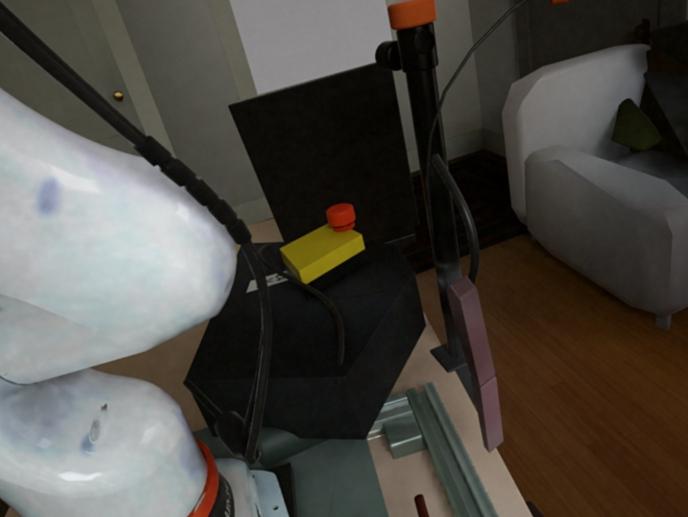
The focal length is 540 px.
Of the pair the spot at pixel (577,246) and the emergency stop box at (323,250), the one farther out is the spot at pixel (577,246).
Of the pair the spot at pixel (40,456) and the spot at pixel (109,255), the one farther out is the spot at pixel (40,456).
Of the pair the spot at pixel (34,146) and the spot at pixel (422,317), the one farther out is the spot at pixel (422,317).
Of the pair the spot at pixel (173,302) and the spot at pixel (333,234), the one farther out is the spot at pixel (333,234).
